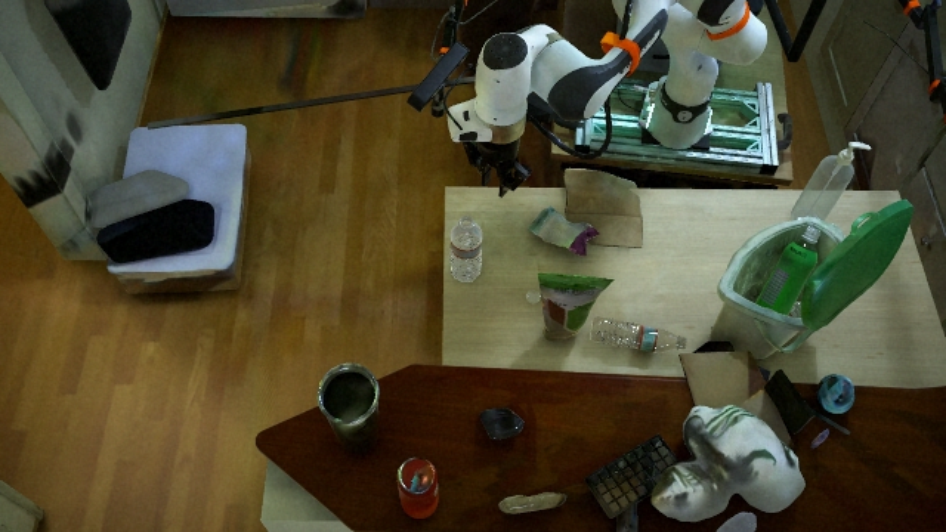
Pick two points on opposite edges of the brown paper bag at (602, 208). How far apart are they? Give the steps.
Physical size ≈ 16.9 cm
Edges: (566, 208), (641, 208)
Size in the image = 641 - 566 = 75 px
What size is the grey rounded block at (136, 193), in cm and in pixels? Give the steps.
Physical size ≈ 29.0 cm
Edges: (93, 209), (182, 178)
Size in the image = √((182 - 93)² + (209 - 178)²) = 94 px
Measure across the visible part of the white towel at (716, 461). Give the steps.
Physical size ≈ 21.3 cm
Edges: (668, 467), (793, 453)
Size in the image = √((793 - 668)² + (467 - 453)²) = 126 px
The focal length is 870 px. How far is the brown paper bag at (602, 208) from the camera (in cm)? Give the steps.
Distance = focal length × physical size / size in the image = 870 × 16.9 / 75 = 196.0 cm
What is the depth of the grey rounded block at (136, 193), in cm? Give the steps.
Distance = focal length × physical size / size in the image = 870 × 29.0 / 94 = 268.4 cm
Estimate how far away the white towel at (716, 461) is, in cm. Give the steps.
Distance = focal length × physical size / size in the image = 870 × 21.3 / 126 = 147.1 cm
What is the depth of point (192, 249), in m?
2.733
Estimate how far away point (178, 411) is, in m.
2.637
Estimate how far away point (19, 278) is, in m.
2.862
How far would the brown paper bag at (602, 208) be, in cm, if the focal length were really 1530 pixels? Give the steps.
Distance = focal length × physical size / size in the image = 1530 × 16.9 / 75 = 344.8 cm
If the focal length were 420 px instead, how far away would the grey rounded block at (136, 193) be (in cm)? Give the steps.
Distance = focal length × physical size / size in the image = 420 × 29.0 / 94 = 129.6 cm
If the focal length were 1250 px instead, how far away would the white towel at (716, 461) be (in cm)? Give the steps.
Distance = focal length × physical size / size in the image = 1250 × 21.3 / 126 = 211.3 cm
